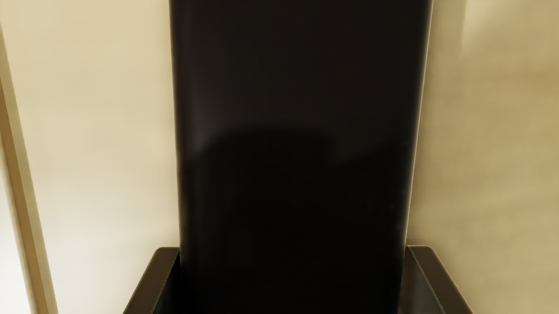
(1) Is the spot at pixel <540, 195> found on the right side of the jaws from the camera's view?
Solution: Yep
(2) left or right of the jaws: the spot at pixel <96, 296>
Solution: Left
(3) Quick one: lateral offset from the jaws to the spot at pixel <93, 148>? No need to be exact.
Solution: Left: 2 in
